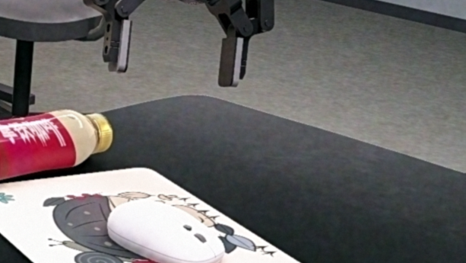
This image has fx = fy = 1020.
Determine the length of the computer mouse at (141,222). Use centimetres. No need to be exact. Say it as you would aloud. Answer: ten centimetres
